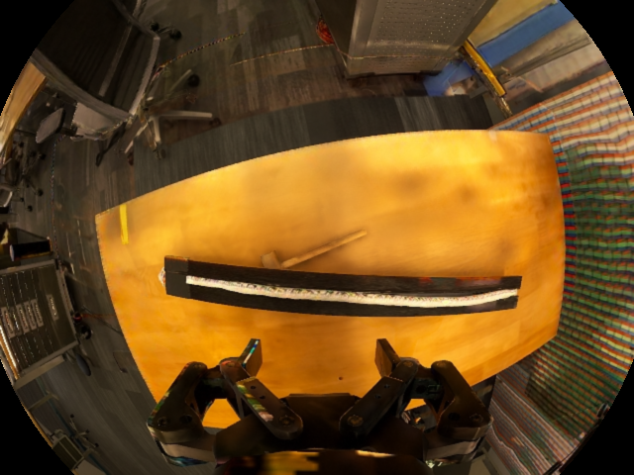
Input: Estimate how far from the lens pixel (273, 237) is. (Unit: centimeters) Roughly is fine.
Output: 39 centimeters
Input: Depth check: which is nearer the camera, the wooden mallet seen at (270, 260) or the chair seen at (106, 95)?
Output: The wooden mallet
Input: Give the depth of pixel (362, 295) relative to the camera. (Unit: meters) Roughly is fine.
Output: 0.33 meters
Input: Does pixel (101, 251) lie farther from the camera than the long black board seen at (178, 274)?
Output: Yes
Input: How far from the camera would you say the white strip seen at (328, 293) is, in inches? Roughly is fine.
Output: 13 inches
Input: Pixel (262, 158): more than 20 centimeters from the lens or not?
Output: Yes
